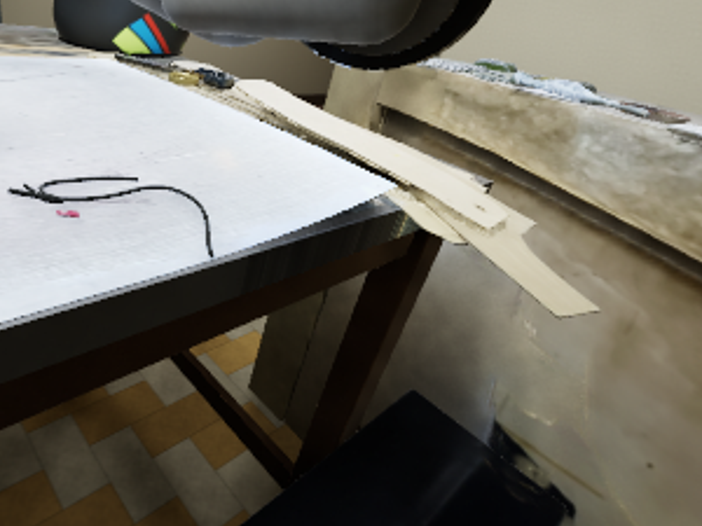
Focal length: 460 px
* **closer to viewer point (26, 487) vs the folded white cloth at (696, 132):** the folded white cloth at (696, 132)
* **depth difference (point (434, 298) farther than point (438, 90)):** 159 mm
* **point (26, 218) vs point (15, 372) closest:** point (15, 372)
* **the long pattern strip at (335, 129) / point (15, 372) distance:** 436 mm
